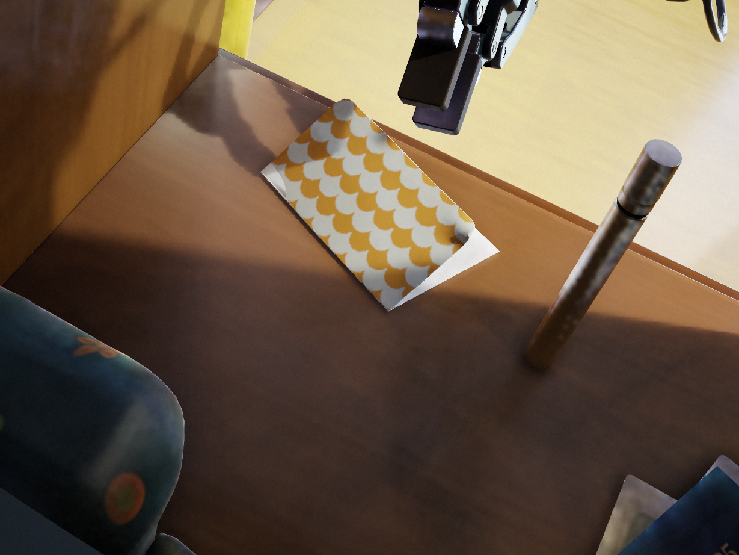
Which of these is closer to the viewer: the thin metallic cylinder at (x=666, y=158) or point (x=736, y=434)? Format: JSON -> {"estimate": "thin metallic cylinder at (x=666, y=158)"}
does the camera sit more than 1000 mm from the folded card at (x=365, y=217)
Format: JSON -> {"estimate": false}
Can you tell me whether point (x=272, y=70) or point (x=240, y=412) is closer to the camera? Format: JSON -> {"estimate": "point (x=240, y=412)"}
What distance separates the thin metallic cylinder at (x=666, y=158) from the folded card at (x=365, y=217)? I need it in millimeters. Format: JSON -> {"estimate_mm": 145}
Report the depth value at point (x=332, y=139). I need it in millimeters. Format: JSON -> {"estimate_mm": 464}
what is distance between point (x=332, y=139) and point (x=736, y=434)
I need it in millimeters. Format: JSON -> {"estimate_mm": 217}
Find the depth of point (x=243, y=268). I need it in millimeters. Format: JSON -> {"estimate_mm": 435}
